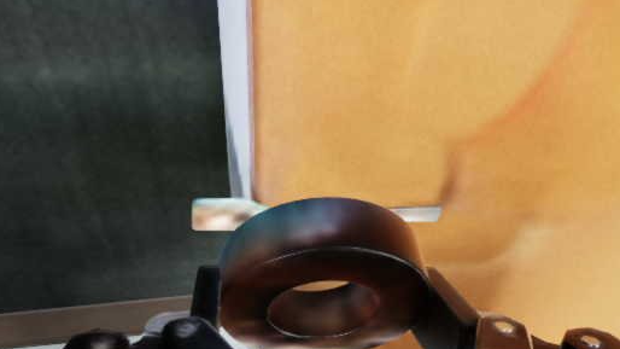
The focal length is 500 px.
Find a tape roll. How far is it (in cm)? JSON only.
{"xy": [354, 256], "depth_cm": 13.2}
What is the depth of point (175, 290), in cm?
118.8
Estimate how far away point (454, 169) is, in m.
0.281
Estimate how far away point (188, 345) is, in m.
0.110
